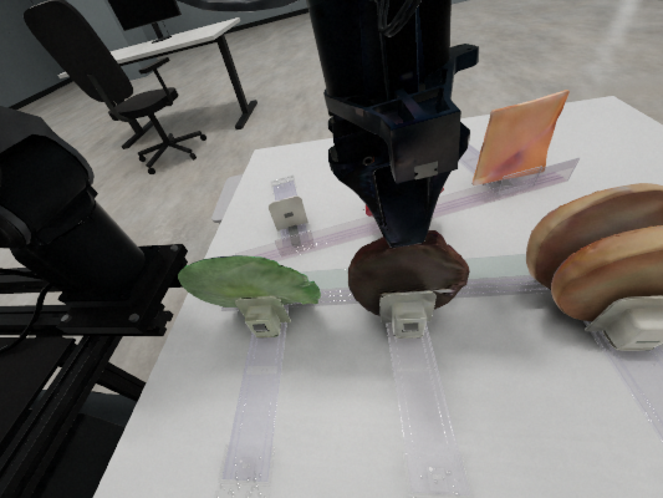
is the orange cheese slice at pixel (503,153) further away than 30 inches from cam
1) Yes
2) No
2) No
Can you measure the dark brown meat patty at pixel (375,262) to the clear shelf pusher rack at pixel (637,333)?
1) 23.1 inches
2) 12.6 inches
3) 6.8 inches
3) 6.8 inches
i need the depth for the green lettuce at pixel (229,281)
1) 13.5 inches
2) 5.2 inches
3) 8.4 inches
3) 8.4 inches
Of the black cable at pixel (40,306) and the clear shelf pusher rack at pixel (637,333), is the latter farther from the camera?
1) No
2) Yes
1) No
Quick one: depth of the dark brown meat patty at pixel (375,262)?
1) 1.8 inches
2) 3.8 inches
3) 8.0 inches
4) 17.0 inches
3) 8.0 inches
